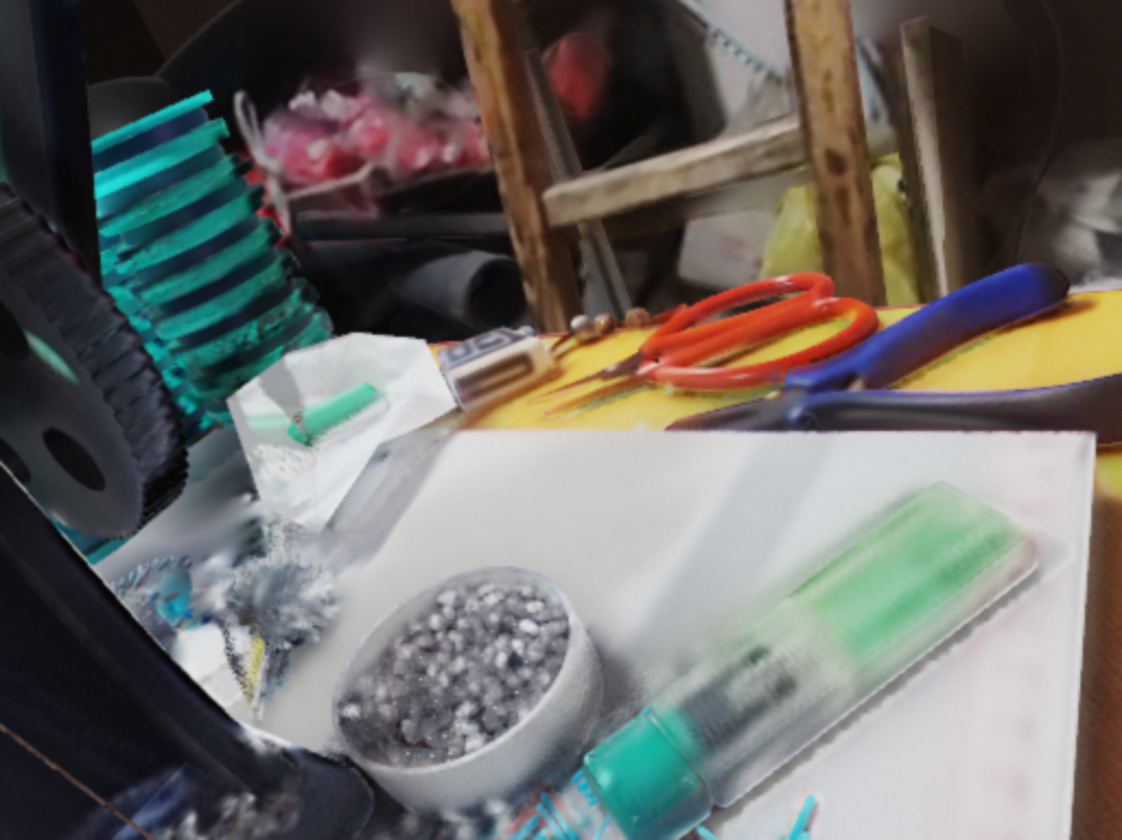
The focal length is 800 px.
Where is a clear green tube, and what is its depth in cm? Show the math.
Pixel: (733, 714)
Edges: (608, 815), (1003, 512)
Apparent size = √((1003 - 608)² + (815 - 512)²) = 498 px
Real size ≈ 8.6 cm
Depth = focal length × real size / apparent size = 800 × 8.6 / 498 = 13.8 cm
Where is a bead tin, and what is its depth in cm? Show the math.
Pixel: (567, 709)
Edges: (380, 786), (568, 598)
Apparent size = √((568 - 380)² + (786 - 598)²) = 266 px
Real size ≈ 4.9 cm
Depth = focal length × real size / apparent size = 800 × 4.9 / 266 = 14.7 cm
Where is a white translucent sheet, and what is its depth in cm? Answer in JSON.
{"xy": [396, 364], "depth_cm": 31.5}
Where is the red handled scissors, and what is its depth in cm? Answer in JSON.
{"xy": [681, 337], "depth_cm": 28.8}
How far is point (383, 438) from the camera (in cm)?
26.2
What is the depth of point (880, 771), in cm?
12.0
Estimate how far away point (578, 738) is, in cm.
14.3
